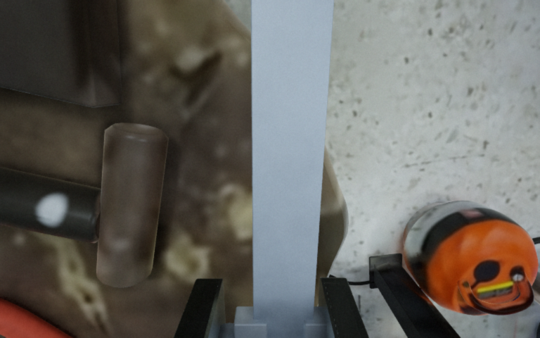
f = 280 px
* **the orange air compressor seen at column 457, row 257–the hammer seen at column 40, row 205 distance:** 20.3 inches
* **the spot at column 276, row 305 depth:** 2.8 inches
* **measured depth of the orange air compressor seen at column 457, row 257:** 17.0 inches
